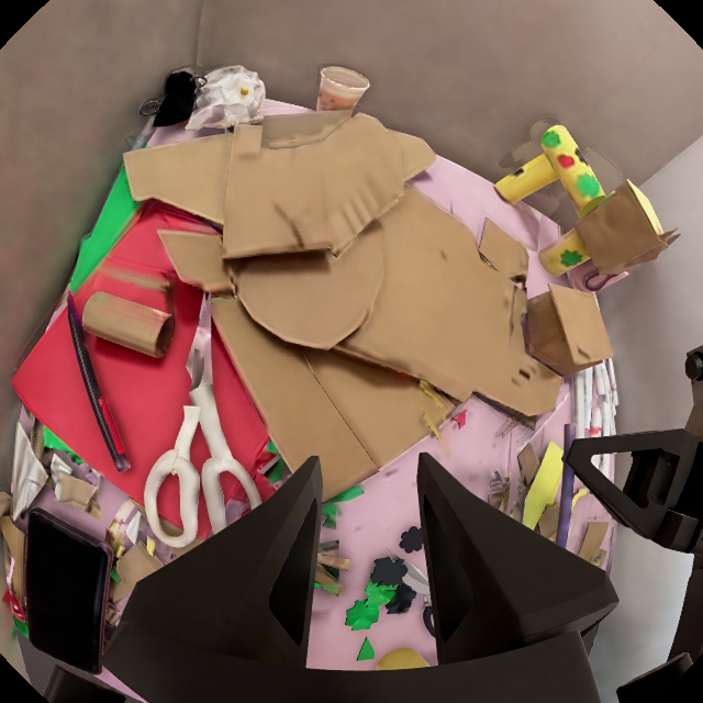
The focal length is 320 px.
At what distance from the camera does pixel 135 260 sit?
0.233m

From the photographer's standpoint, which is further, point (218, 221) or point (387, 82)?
point (387, 82)

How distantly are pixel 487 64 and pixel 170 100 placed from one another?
0.448m

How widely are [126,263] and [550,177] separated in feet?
1.893

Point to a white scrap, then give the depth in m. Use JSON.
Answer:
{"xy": [25, 472], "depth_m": 0.148}

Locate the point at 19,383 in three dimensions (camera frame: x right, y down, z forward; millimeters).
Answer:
(-266, 26, 155)

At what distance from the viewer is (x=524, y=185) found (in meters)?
0.427

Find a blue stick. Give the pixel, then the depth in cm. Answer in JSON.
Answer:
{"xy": [568, 491], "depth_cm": 14.5}

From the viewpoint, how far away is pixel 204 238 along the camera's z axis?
0.834ft

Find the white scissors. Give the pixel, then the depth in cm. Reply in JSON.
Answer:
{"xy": [188, 473], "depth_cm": 19.4}

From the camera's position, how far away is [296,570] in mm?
79

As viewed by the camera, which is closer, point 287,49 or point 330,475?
point 330,475

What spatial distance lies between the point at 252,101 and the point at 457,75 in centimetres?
31.5

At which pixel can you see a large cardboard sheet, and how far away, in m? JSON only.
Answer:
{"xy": [464, 326], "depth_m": 0.327}

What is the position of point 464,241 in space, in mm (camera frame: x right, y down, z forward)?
(145, -142, 376)

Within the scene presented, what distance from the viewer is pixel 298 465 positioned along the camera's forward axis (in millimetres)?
218

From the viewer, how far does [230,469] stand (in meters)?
0.211

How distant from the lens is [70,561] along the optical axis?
13.8cm

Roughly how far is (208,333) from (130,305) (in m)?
0.065

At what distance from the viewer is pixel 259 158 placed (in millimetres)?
278

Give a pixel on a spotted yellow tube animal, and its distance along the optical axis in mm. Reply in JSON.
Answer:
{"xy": [627, 232], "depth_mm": 279}

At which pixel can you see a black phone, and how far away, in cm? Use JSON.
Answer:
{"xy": [64, 551], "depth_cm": 13.8}

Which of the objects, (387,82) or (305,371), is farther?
(387,82)
